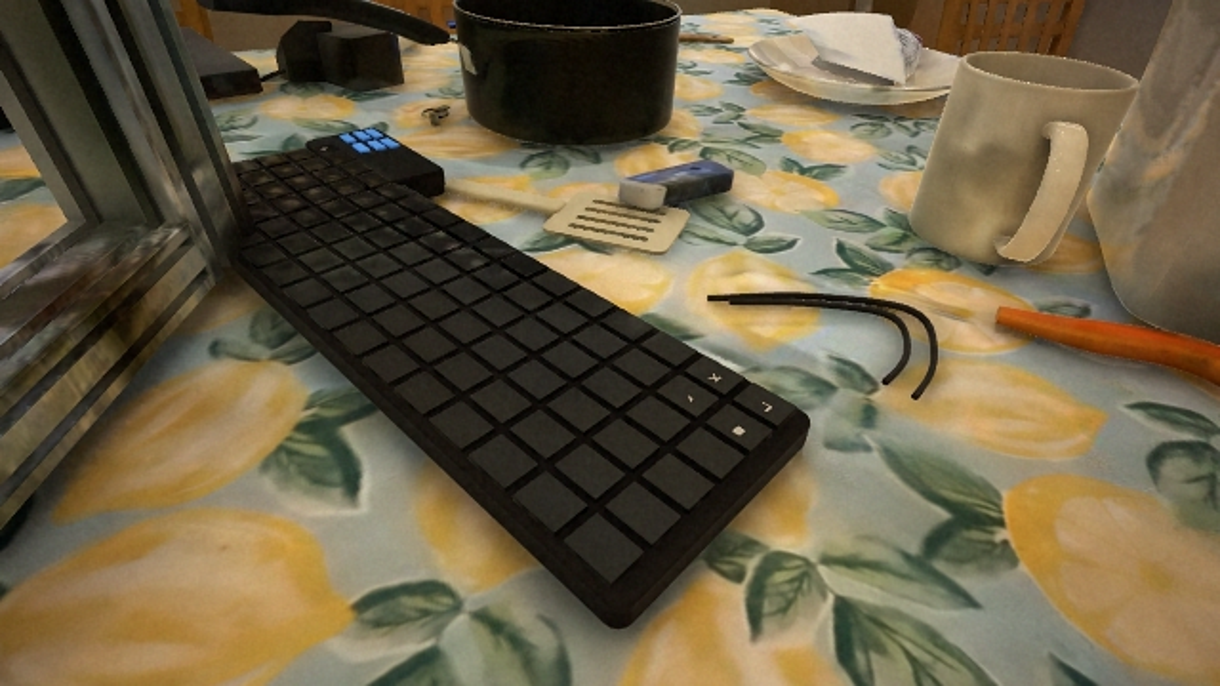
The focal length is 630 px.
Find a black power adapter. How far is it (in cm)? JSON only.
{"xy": [359, 54], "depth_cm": 56.2}
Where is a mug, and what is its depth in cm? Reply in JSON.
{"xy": [1009, 111], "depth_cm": 31.7}
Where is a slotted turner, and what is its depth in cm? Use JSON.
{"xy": [664, 227], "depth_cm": 37.8}
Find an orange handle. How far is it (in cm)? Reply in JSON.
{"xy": [1098, 334], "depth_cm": 29.0}
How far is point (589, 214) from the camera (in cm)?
38.8
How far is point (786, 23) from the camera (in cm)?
94.1
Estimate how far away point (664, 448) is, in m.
0.218
